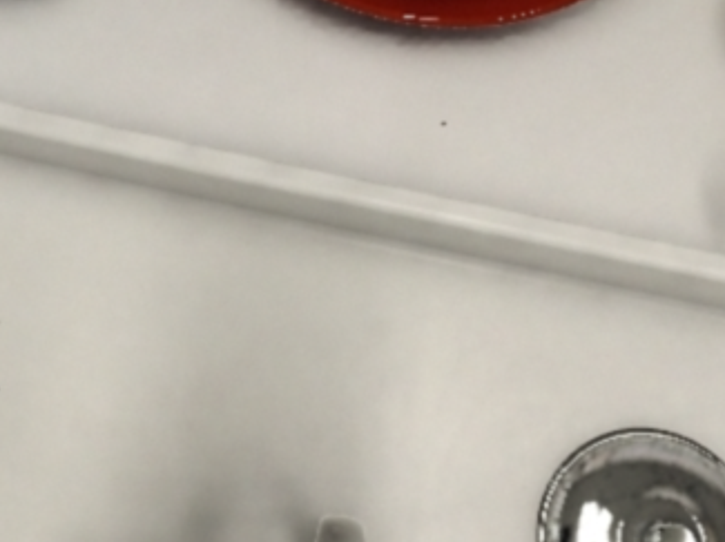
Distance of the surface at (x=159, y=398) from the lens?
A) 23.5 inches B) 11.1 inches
B)
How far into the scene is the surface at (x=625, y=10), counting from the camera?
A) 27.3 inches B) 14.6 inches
B)
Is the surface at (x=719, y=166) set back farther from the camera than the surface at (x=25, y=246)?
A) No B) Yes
B)
